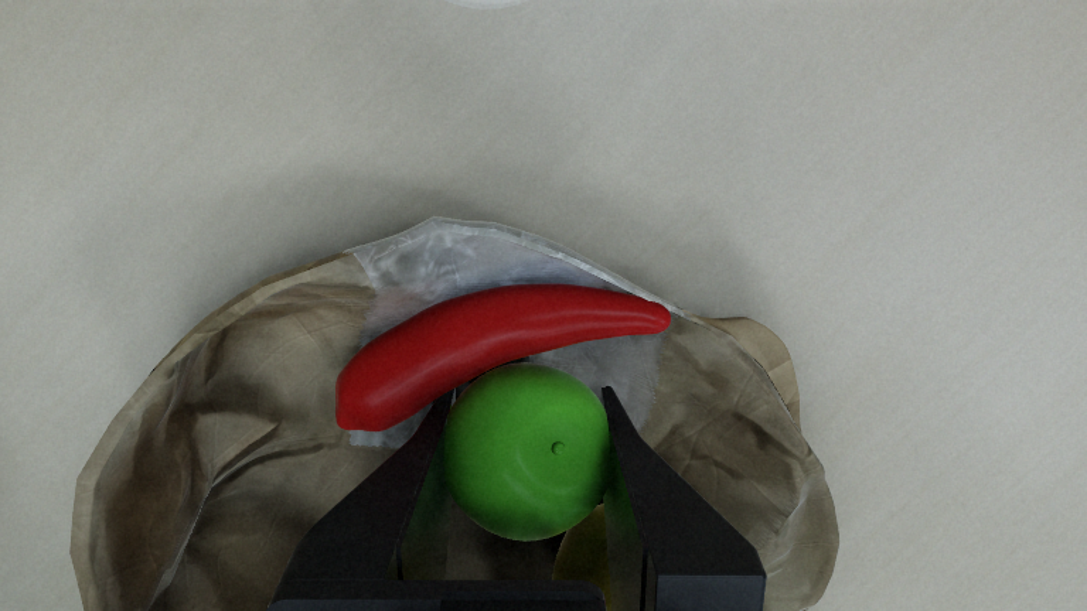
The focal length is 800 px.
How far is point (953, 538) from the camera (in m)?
0.270
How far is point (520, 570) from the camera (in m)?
0.246
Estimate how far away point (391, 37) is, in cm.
20.3
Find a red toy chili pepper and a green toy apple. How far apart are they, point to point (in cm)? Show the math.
Red toy chili pepper: pixel (413, 361), depth ≈ 19.9 cm
Green toy apple: pixel (522, 475), depth ≈ 18.6 cm
Gap in the image plane ≈ 3.7 cm
Depth gap = 19.9 − 18.6 = 1.3 cm
Total distance = √(gap in the image plane² + depth gap²) = √(3.7² + 1.3²) = 3.9 cm
